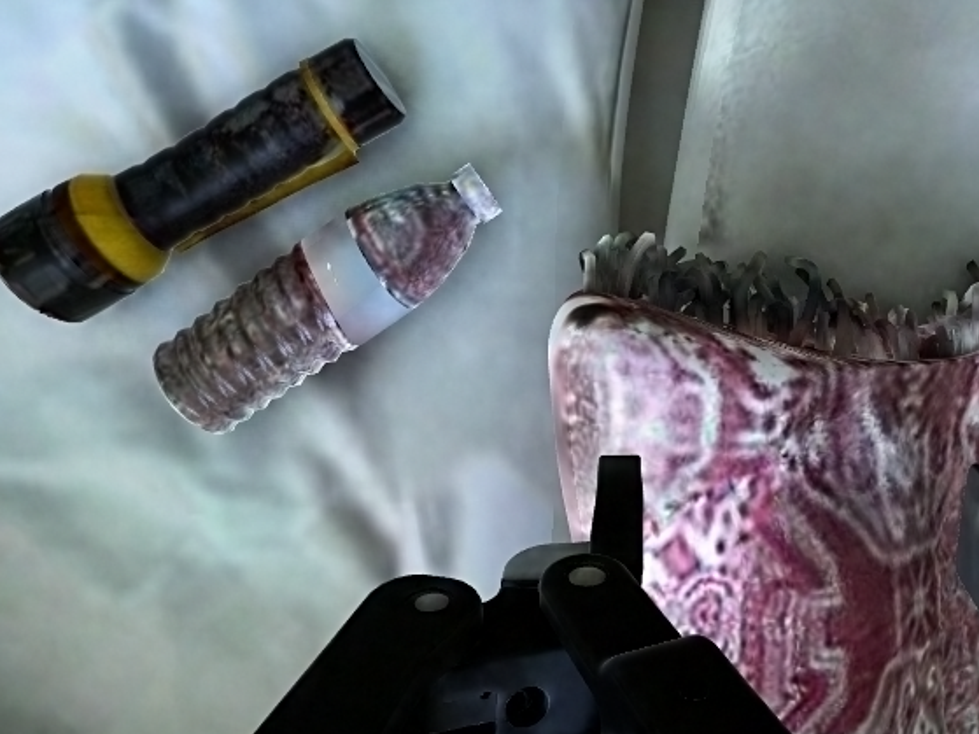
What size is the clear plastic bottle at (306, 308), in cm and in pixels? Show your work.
Actual size ≈ 17.8 cm
Endpoints: (170, 402), (464, 201)
Apparent size = √((464 - 170)² + (402 - 201)²) = 356 px
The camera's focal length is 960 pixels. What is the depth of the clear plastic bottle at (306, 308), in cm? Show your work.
Depth = focal length · actual size / apparent size = 960 · 17.8 / 356 = 48.0 cm
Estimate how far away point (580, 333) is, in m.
0.36
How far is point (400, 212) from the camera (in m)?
0.48
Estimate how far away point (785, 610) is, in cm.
37.8
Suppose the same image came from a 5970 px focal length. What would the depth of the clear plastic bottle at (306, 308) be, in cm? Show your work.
Depth = focal length · actual size / apparent size = 5970 · 17.8 / 356 = 298.5 cm
